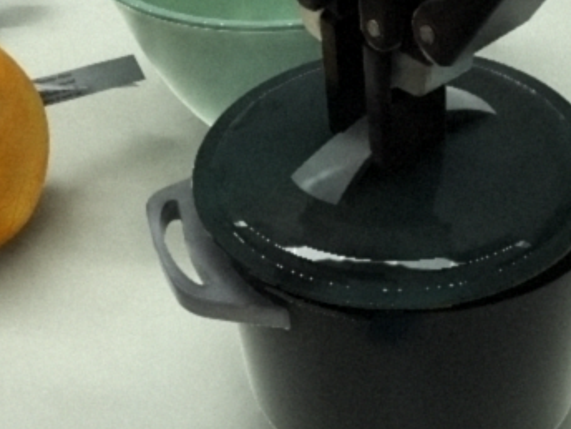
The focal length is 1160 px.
Operator: What's the range from the camera to pixel x=105, y=35? (in mm) Use a full sentence.
Robot: Seen from the camera, pixel x=105, y=35 lies at a depth of 568 mm.
Operator: Estimate how far from the lens pixel x=334, y=384 is. (in mm) Tell me briefly.
Robot: Pixel x=334, y=384 has a depth from the camera of 307 mm.
Operator: What's the straight distance from pixel x=334, y=384 over to pixel x=392, y=160? (in mm) Tell me briefly.
Robot: Straight-line distance, pixel x=334, y=384 to pixel x=392, y=160: 62 mm.
Operator: Tell me the distance between the camera and pixel x=281, y=215. (in mm) Tell me briefly.
Robot: Pixel x=281, y=215 lies at roughly 297 mm from the camera.
Operator: Would you say pixel x=385, y=155 or pixel x=165, y=424 is farther from the camera? Use a full sentence.
Robot: Of pixel x=385, y=155 and pixel x=165, y=424, the one farther from the camera is pixel x=165, y=424.
